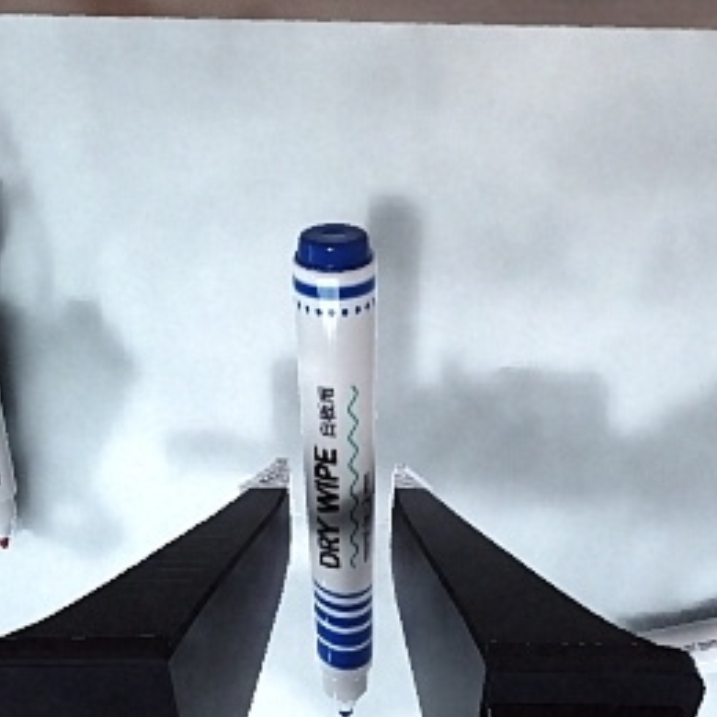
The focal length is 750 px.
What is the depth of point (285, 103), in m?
0.197
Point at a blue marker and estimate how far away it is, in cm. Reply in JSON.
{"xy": [348, 580], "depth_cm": 16.7}
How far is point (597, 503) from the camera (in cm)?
22.5
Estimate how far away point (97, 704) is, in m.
0.094
